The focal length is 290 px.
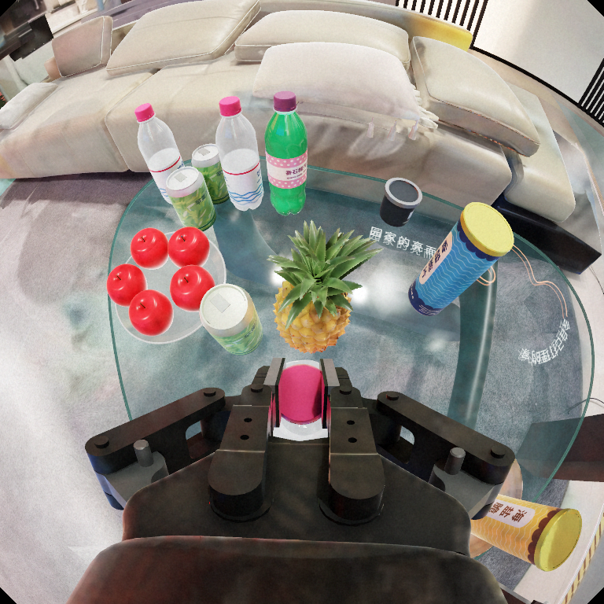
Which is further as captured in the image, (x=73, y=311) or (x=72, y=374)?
(x=73, y=311)

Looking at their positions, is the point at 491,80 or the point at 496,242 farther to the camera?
the point at 491,80

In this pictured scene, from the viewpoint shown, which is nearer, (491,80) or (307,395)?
(307,395)

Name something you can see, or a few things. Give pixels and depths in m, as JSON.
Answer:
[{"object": "blue chips can", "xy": [461, 260], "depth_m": 0.295}, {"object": "green soda bottle", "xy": [289, 175], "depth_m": 0.407}, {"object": "yellow chips can", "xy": [528, 526], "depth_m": 0.160}, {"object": "water bottle", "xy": [248, 193], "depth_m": 0.461}, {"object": "red apple", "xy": [191, 247], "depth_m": 0.400}, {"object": "sofa cushion", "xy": [443, 93], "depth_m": 0.560}]

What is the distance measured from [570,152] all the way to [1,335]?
2903mm

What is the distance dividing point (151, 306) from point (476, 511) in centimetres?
40.4

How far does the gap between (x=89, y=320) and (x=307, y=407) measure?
3.365 feet

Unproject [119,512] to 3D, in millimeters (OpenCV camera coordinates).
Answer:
(-559, 646, 584)

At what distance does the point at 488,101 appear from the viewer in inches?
21.27

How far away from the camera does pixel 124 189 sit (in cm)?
105.7

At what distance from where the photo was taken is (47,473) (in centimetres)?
59.6

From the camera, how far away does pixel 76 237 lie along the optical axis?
3.156 ft

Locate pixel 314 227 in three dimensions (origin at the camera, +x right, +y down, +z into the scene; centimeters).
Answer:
(1.2, -7.3, 27.4)

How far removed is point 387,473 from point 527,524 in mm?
298

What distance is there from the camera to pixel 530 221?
79.3 centimetres

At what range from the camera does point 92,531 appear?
53.9 cm

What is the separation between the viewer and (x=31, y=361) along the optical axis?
749 millimetres

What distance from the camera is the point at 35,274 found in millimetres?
893
